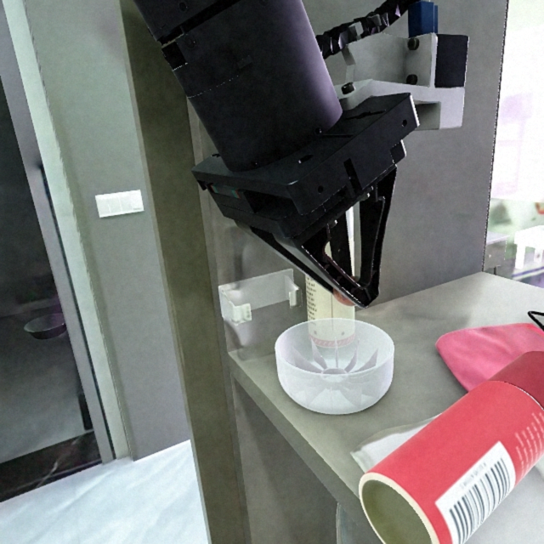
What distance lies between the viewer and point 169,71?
25.3 cm

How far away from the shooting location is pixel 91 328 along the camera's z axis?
5.831 ft

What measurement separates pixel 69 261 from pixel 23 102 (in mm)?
604

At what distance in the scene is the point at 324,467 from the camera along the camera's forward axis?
19.9cm

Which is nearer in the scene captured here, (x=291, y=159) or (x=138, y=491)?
(x=291, y=159)

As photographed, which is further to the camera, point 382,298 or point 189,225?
point 382,298

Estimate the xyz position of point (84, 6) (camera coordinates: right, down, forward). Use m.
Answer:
(-0.656, -0.930, 1.436)

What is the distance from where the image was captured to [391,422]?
0.22 meters

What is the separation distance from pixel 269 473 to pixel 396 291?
0.19 meters

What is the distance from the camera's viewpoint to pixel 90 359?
1822 millimetres

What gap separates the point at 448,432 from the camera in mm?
156

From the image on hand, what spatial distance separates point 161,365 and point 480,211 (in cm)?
175.4

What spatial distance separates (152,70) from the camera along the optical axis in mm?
248

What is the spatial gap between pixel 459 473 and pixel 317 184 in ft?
0.36

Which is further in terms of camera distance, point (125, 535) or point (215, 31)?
point (125, 535)

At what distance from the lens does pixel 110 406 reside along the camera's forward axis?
190.6cm

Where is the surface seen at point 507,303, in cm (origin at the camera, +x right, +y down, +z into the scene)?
(19.9, 2.6, 34.5)
